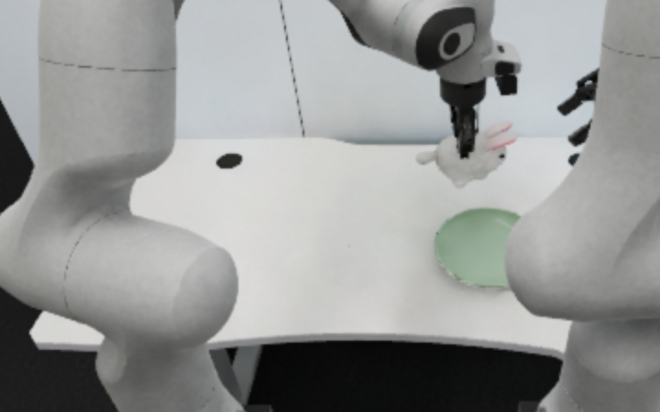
Query: point (574,396) or the white rabbit doll @ (451,167) nearer to camera
Result: point (574,396)
Query: Guess how far point (618,195) is from the lens. Use cm. Digits only.
Result: 49.0
Query: Taking depth into account, what's the distance between point (618,195) and the white rabbit doll @ (451,167) in cm? Digits only.
Result: 60.2
Query: Depth of point (131,299) from the viewer in cm? Digits only.
Result: 55.8
Query: How far is point (123,66) from me, looking through this camera in cm? Digits only.
Result: 53.2
Query: Range to point (134,314) in cm? Digits only.
Result: 56.0
Query: Report the depth value at point (626,227). Use cm. Digits only.
Result: 49.1
